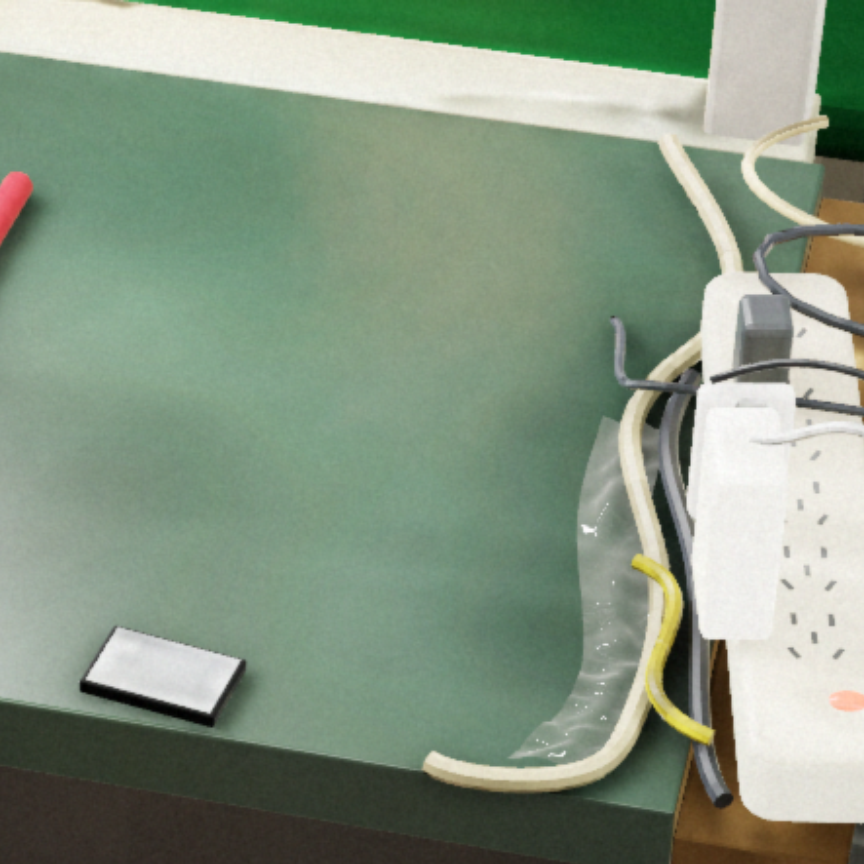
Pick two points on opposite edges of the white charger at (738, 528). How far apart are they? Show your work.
Real size ≈ 8.1 cm
Edge pixels: (727, 639), (752, 407)
Apparent size = √((752 − 727)² + (639 − 407)²) = 233 px
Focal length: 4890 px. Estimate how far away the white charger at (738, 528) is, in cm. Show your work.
Depth = focal length × real size / apparent size = 4890 × 8.1 / 233 = 170.0 cm
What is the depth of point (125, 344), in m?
1.89
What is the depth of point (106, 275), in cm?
191.9
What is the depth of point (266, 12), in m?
2.06
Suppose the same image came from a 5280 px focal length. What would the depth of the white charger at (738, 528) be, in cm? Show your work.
Depth = focal length × real size / apparent size = 5280 × 8.1 / 233 = 183.6 cm
